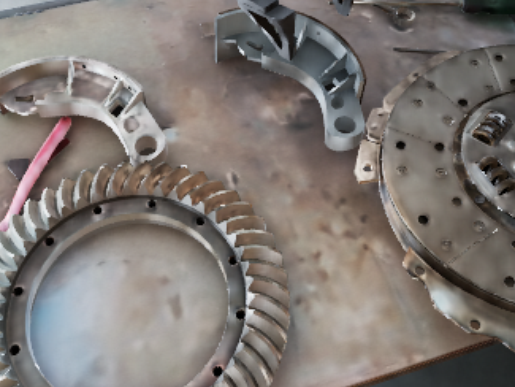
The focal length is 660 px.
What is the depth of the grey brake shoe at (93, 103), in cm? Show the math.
True span ≈ 17.3 cm
Opposite edges: (6, 69), (161, 130)
Span in pixels = √((161 − 6)² + (130 − 69)²) = 167 px
Distance = focal length × true span ÷ span in pixels = 660 × 17.3 ÷ 167 = 68.4 cm
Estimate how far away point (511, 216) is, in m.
0.60
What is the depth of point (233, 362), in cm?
53.4
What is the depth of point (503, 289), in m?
0.54
